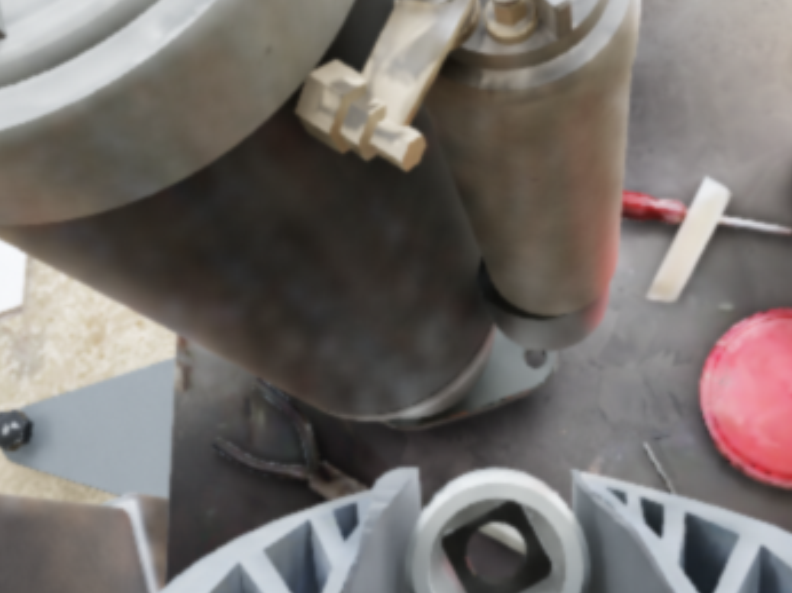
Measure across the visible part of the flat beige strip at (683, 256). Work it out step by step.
Actual size ≈ 8.4 cm
Endpoints: (661, 302), (720, 183)
Size in the image = √((720 - 661)² + (302 - 183)²) = 133 px
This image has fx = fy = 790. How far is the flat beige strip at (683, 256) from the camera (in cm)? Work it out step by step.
Distance = focal length × actual size / size in the image = 790 × 8.4 / 133 = 49.9 cm
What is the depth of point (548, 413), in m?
0.494
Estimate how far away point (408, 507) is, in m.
0.113
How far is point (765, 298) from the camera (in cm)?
49.7
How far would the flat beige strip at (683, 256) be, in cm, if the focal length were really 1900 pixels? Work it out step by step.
Distance = focal length × actual size / size in the image = 1900 × 8.4 / 133 = 120.0 cm
